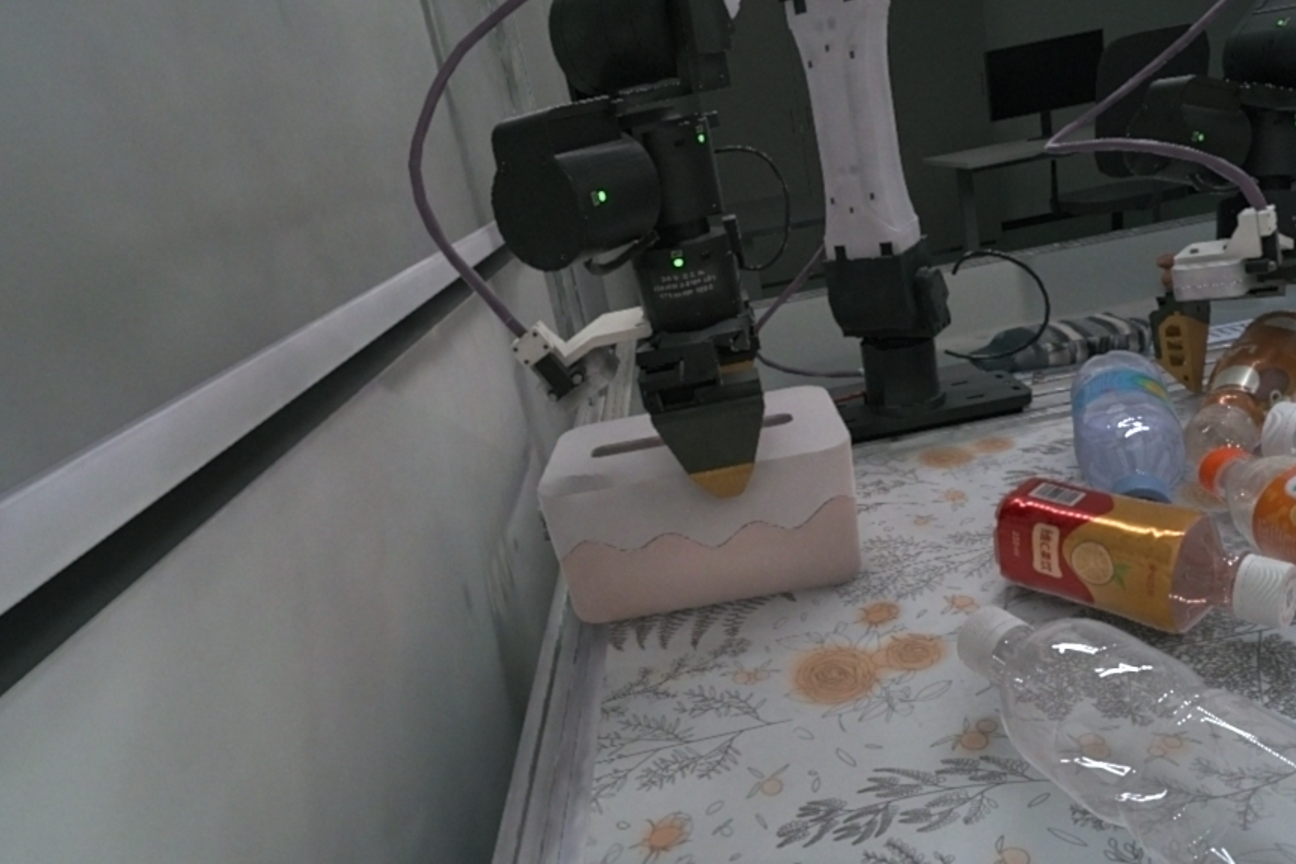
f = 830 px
Operator: How broad is the plastic bottle located at (1167, 545)? Use m. A rough figure will do. Reply in plain English.
Robot: About 0.06 m.
Operator: i need the depth for the plastic bottle located at (1167, 545)
Use m. A rough figure will do. Reply in plain English.
Robot: Around 0.39 m.
Operator: distance from camera to the pale blue plastic bottle located at (1108, 450)? Use m. A rough figure will do. Reply in plain English.
Robot: Around 0.50 m.
